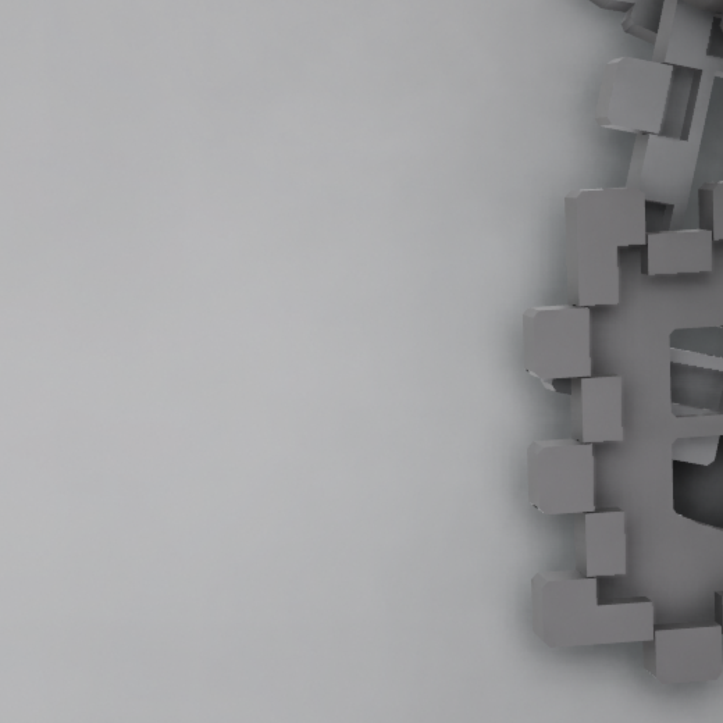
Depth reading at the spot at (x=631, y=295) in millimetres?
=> Approximately 195 mm
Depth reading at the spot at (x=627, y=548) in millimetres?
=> Approximately 198 mm
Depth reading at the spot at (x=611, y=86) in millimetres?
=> Approximately 195 mm
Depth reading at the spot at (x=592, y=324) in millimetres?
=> Approximately 194 mm
